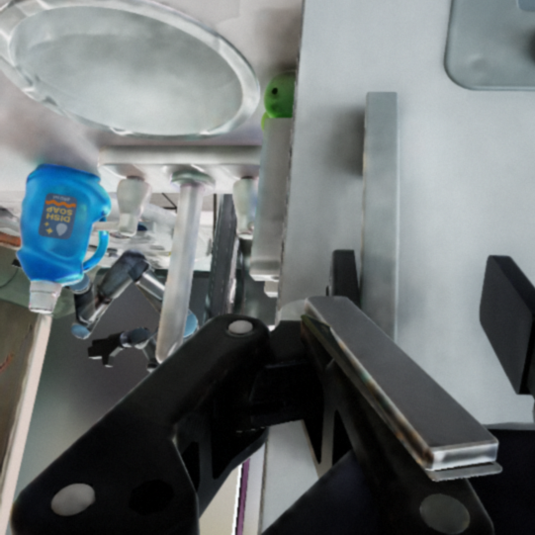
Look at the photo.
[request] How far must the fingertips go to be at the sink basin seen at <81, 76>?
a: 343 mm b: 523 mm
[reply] a
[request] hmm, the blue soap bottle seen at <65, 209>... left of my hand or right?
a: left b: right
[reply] a
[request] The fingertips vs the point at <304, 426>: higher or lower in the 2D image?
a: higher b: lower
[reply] a
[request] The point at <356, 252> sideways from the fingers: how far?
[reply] left: 16 mm
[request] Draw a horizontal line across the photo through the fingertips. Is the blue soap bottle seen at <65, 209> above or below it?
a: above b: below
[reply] a
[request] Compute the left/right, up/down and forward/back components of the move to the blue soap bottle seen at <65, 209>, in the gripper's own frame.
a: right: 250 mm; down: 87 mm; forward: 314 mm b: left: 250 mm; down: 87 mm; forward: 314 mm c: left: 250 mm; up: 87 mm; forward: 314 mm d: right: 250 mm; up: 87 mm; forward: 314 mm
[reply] b
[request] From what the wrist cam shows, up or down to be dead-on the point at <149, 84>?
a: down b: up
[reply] b
